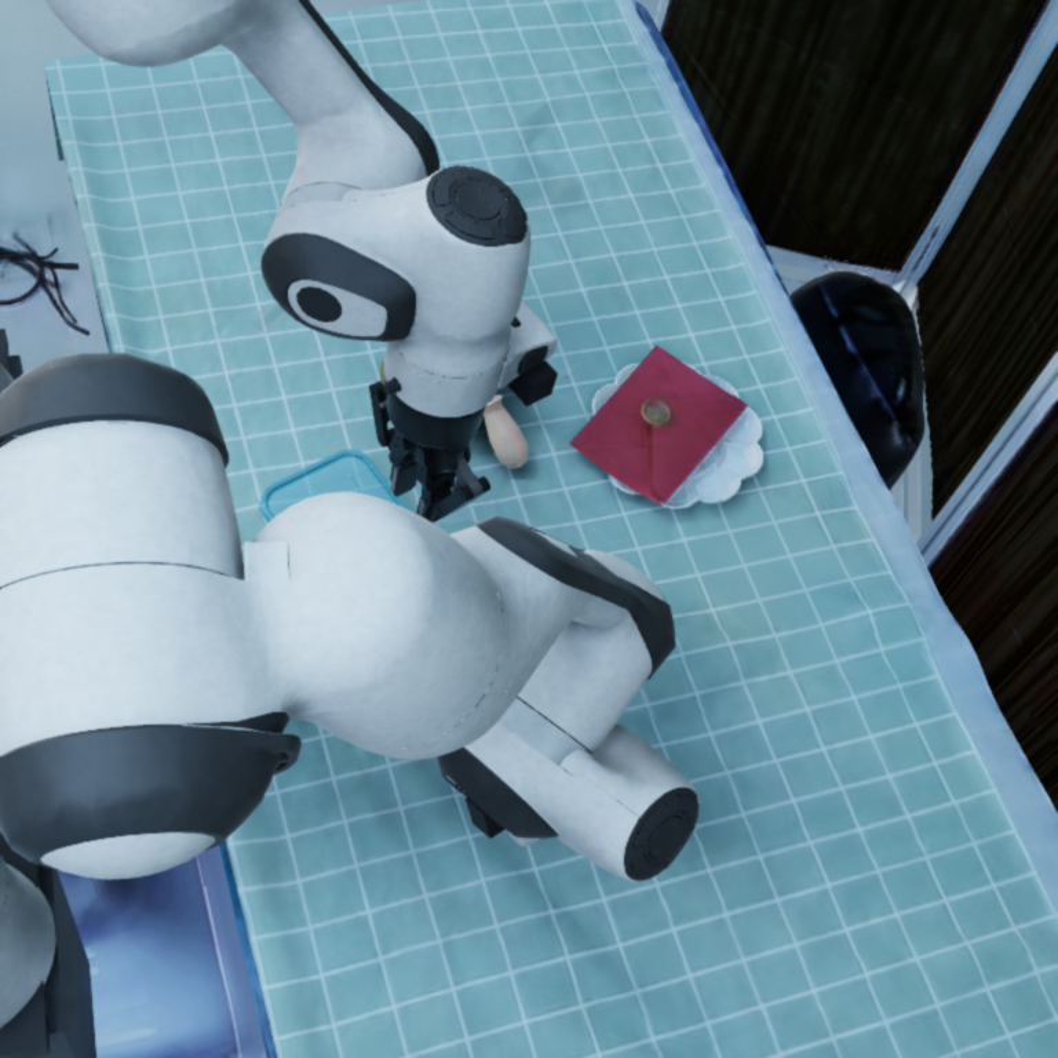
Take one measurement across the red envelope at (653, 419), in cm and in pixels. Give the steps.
True size ≈ 11.2 cm
Edges: (617, 388), (701, 460)
Size in pixels = √((701 - 617)² + (460 - 388)²) = 111 px
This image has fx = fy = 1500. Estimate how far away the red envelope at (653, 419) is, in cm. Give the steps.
Distance = focal length × true size / size in pixels = 1500 × 11.2 / 111 = 151.4 cm
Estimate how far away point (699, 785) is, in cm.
131.1
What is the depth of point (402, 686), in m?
0.645
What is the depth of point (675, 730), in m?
1.337
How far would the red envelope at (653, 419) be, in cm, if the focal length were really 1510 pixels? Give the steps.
Distance = focal length × true size / size in pixels = 1510 × 11.2 / 111 = 152.4 cm
